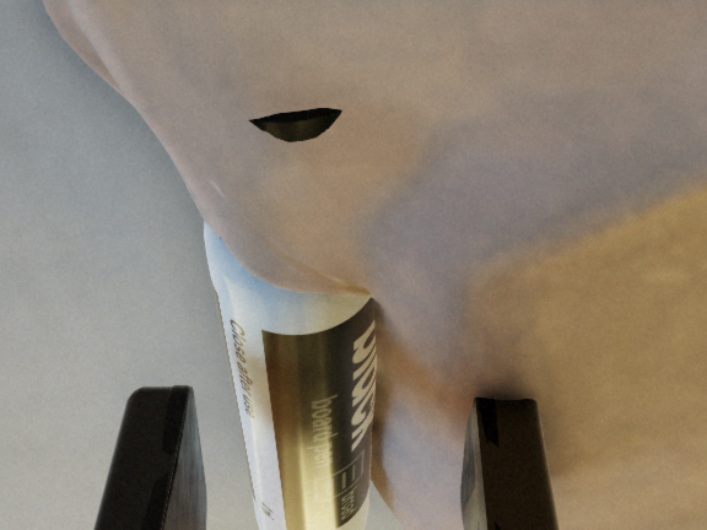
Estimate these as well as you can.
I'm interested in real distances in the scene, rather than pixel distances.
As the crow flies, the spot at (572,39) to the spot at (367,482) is 0.10 m.
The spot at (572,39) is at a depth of 0.06 m.
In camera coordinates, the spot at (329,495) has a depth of 0.14 m.
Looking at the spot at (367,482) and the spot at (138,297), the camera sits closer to the spot at (138,297).
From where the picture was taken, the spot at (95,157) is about 0.11 m away.
